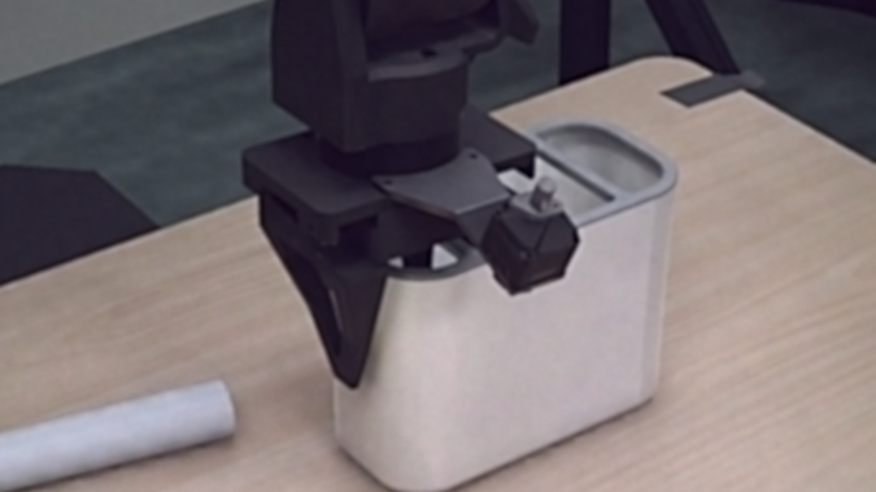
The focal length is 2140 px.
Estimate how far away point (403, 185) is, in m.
0.805
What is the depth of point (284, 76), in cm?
81.2
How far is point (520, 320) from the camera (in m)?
0.872
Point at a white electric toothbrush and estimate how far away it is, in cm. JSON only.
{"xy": [196, 417], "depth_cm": 92.7}
